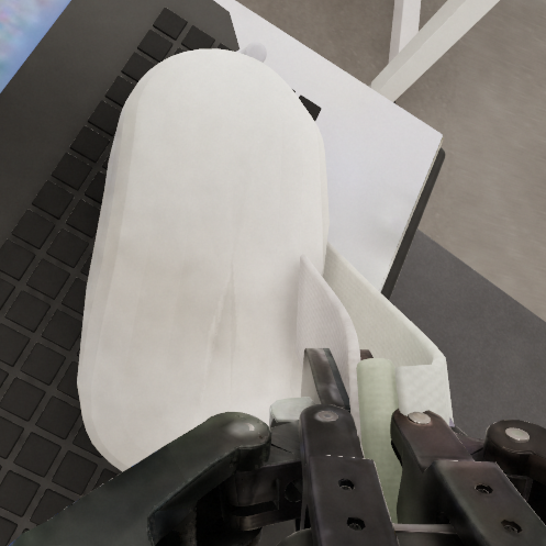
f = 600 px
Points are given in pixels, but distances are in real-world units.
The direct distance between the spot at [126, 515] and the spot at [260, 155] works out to 17.4 centimeters.
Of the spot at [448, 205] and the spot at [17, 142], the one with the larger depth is the spot at [448, 205].
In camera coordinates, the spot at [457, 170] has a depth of 160.7 centimeters.
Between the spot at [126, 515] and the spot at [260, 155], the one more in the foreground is the spot at [126, 515].
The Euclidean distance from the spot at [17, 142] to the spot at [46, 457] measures 15.9 centimeters.
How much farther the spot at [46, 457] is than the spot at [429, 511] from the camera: 15.8 centimeters.
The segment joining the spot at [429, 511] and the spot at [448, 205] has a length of 152.8 centimeters.
